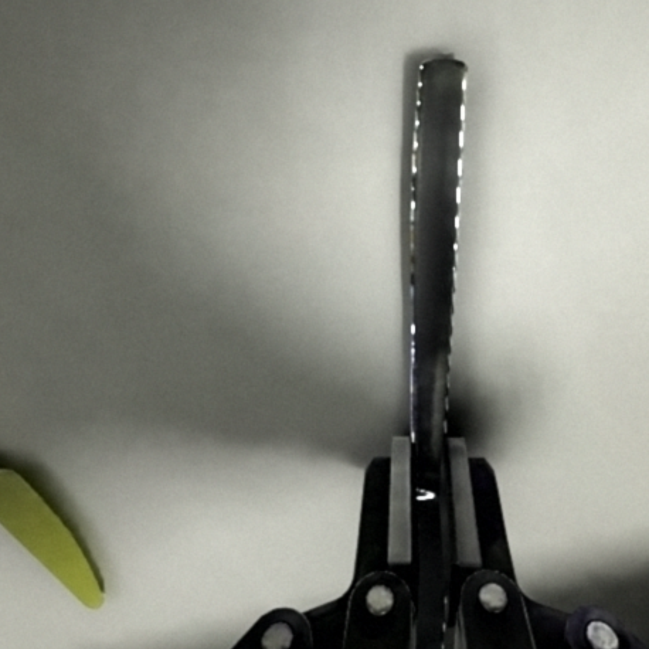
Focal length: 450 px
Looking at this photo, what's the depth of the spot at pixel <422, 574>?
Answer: About 6.1 inches.
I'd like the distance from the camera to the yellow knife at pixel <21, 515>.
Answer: 6.6 inches from the camera.
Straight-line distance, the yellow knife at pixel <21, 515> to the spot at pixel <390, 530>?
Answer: 4.8 inches or so.
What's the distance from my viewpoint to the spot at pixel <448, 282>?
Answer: It's roughly 3.9 inches from the lens.
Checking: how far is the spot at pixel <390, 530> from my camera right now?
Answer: Maybe 4.1 inches.
